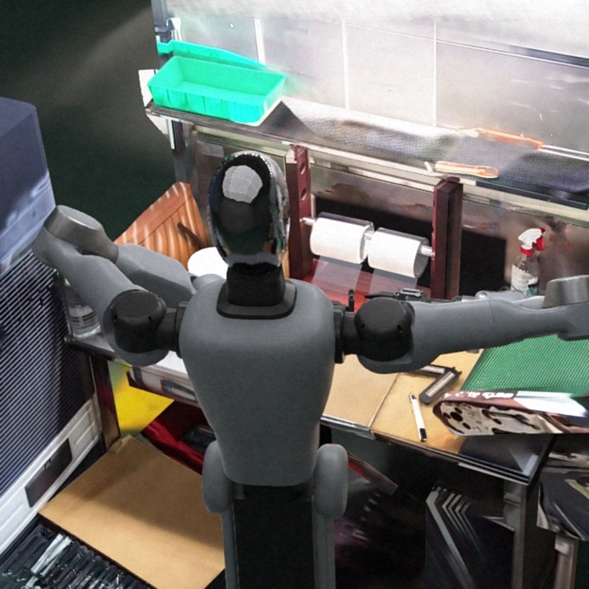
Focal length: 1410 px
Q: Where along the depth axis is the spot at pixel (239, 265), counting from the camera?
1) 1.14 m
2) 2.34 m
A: 2
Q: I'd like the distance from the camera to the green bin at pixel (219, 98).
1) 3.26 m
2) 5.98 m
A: 1
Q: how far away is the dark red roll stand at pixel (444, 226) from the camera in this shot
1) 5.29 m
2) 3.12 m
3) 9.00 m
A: 2
